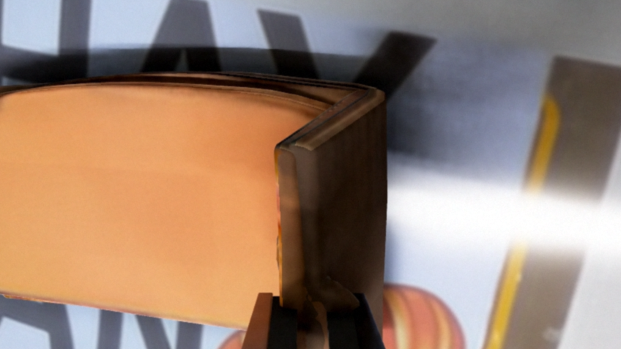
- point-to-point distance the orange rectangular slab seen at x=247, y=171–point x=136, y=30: 8.3cm
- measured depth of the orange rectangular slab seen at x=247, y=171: 25.1cm
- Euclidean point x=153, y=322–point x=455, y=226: 15.0cm
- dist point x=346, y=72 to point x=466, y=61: 4.5cm
